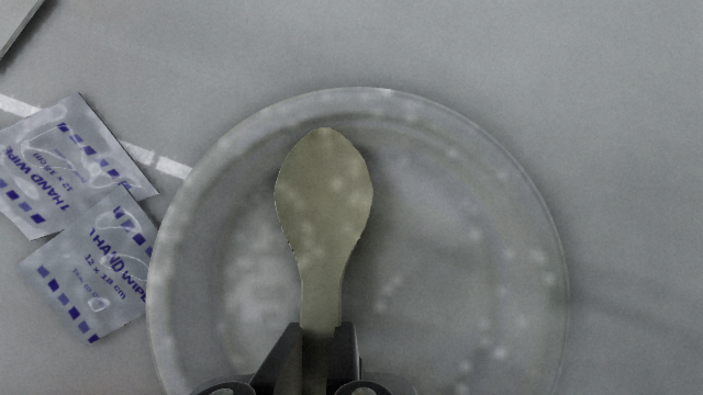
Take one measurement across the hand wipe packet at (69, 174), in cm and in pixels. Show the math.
Physical size ≈ 4.9 cm
Endpoints: (43, 108), (84, 212)
Size in pixels = √((84 - 43)² + (212 - 108)²) = 112 px
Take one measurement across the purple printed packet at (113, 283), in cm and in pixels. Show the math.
Physical size ≈ 4.8 cm
Endpoints: (69, 226), (139, 316)
Size in pixels = √((139 - 69)² + (316 - 226)²) = 114 px
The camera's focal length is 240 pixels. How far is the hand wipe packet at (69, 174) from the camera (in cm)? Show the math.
Distance from the camera = focal length · physical size / size in pixels = 240 · 4.9 / 112 = 10.5 cm
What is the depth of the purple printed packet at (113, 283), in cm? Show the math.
Distance from the camera = focal length · physical size / size in pixels = 240 · 4.8 / 114 = 10.1 cm
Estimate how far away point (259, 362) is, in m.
0.097
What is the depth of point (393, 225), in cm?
9.9
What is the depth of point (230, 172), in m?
0.088
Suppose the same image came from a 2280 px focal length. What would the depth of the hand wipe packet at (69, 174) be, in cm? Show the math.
Distance from the camera = focal length · physical size / size in pixels = 2280 · 4.9 / 112 = 99.8 cm
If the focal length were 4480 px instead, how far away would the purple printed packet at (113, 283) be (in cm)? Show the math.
Distance from the camera = focal length · physical size / size in pixels = 4480 · 4.8 / 114 = 188.6 cm
